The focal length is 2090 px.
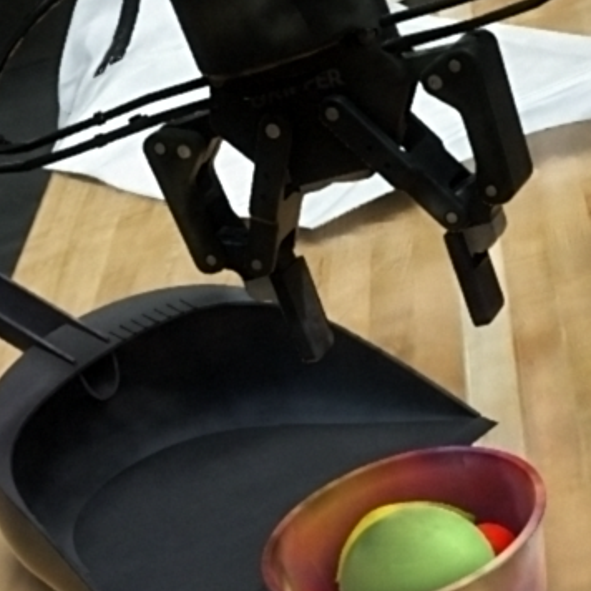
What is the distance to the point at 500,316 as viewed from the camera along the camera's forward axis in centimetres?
112.6

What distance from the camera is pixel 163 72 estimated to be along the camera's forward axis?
165.4 centimetres

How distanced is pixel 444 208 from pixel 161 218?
685 mm

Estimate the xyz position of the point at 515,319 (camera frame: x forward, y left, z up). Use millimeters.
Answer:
(1117, -117, -13)

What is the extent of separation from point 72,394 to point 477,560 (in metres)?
0.345

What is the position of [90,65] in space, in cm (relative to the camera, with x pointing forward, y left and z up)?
(178.0, 17.4, 19.5)

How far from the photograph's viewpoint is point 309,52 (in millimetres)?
738

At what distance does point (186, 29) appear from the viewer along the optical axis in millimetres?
756

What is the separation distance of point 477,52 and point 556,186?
1.748 feet

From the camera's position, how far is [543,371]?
105.4 cm

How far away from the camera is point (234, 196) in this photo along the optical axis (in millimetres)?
1412

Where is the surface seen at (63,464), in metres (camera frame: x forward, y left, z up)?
(1.105, 0.122, -0.089)

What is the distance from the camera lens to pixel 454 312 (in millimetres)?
1148

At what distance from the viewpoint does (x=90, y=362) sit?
104.5cm

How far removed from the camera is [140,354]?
3.658ft

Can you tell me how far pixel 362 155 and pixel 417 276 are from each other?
0.452m

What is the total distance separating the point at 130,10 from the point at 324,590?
970mm

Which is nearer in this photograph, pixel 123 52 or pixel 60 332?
pixel 60 332

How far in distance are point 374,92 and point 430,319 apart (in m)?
0.407
